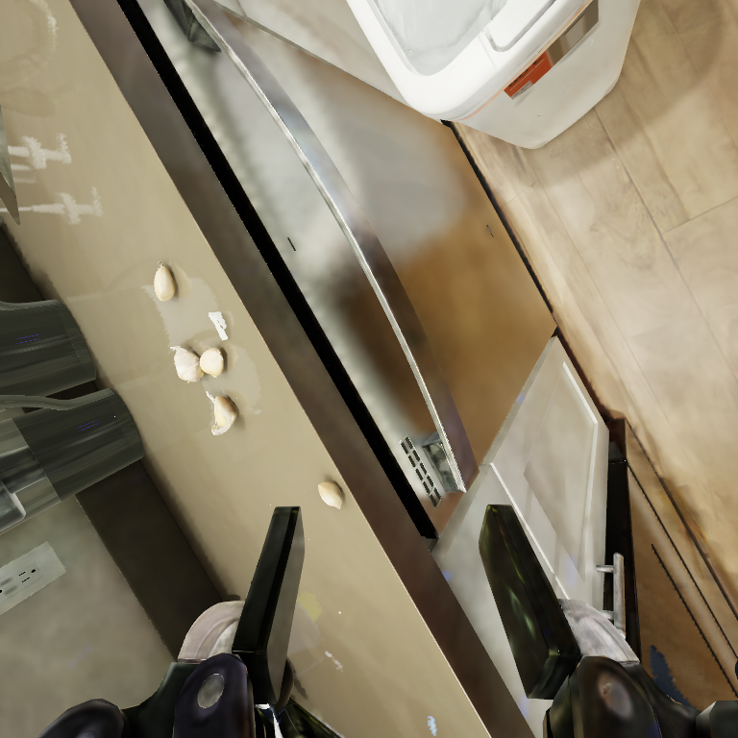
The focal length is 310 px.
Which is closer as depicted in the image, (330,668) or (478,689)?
(478,689)

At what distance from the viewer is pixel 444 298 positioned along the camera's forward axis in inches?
18.06

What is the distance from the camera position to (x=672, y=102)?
65.1 cm

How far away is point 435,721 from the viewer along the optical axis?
0.281 m

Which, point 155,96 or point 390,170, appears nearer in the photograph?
point 155,96

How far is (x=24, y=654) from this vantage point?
48.5 cm

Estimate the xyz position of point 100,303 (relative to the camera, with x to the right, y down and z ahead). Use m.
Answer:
(-0.365, -0.089, 0.422)

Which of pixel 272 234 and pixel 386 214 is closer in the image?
pixel 272 234

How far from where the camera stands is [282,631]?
0.076m

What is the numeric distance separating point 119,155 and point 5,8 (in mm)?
196

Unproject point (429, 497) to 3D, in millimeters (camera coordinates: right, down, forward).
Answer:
(57, 122, 295)

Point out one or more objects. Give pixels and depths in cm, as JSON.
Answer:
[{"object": "white trash bin", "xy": [550, 72], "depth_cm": 45.5}, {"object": "garlic clove", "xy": [162, 290], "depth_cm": 26.8}, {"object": "narrow cabinet door", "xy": [569, 514], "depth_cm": 50.7}, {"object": "dark water filter pitcher", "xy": [61, 465], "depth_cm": 46.6}]

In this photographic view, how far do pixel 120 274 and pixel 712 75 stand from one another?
1094 millimetres

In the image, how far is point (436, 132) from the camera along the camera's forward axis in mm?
725

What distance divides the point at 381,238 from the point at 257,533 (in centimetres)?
40.1

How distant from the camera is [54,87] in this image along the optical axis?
279mm

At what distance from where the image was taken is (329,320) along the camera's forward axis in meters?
0.290

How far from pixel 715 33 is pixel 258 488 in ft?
3.687
